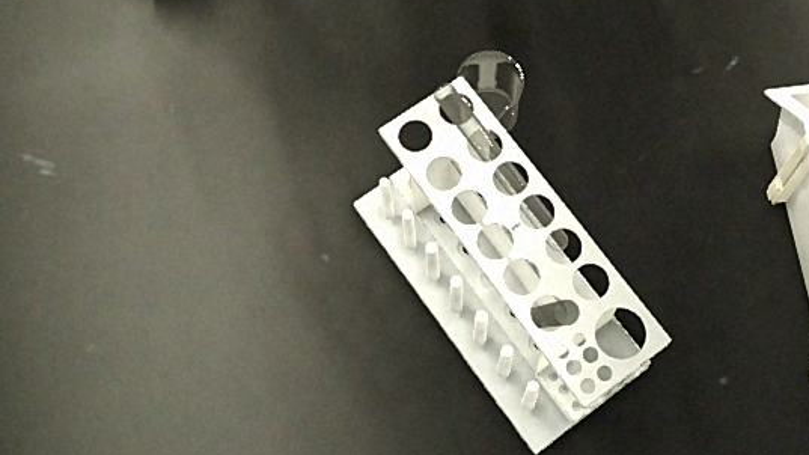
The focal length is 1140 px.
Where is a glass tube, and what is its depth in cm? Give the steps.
Location: (490, 151)
Opposite edges: (439, 86), (494, 159)
Size in the image = √((494 - 439)² + (159 - 86)²) = 91 px
True size ≈ 6.1 cm
Depth = focal length · true size / size in the image = 1140 · 6.1 / 91 = 76.4 cm
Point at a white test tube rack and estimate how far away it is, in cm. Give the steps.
Location: (580, 348)
Opposite edges: (390, 123), (605, 400)
Size in the image = √((605 - 390)² + (400 - 123)²) = 351 px
True size ≈ 22.2 cm
Depth = focal length · true size / size in the image = 1140 · 22.2 / 351 = 72.1 cm
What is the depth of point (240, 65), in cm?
87.0
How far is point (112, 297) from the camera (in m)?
0.80
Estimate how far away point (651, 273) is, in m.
0.81
